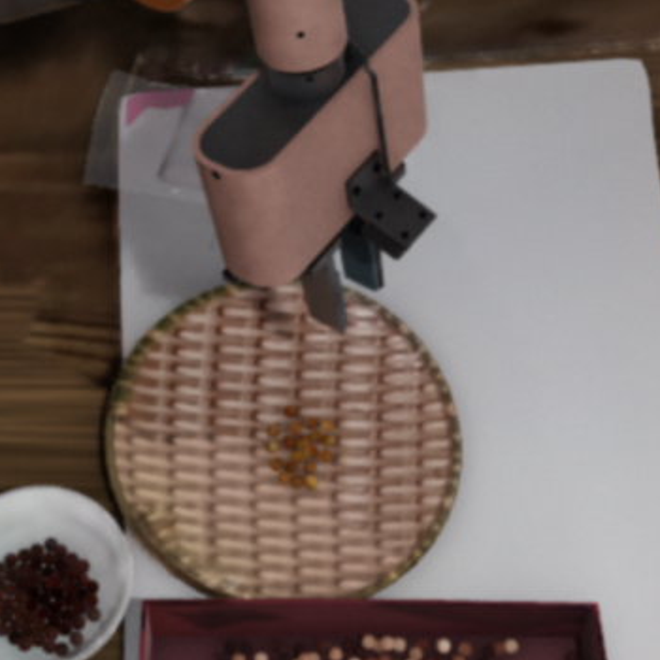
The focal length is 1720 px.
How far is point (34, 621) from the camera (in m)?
1.01
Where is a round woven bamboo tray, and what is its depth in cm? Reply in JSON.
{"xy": [215, 527], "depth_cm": 102.9}
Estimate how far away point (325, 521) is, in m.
1.03
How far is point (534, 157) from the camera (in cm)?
115.8
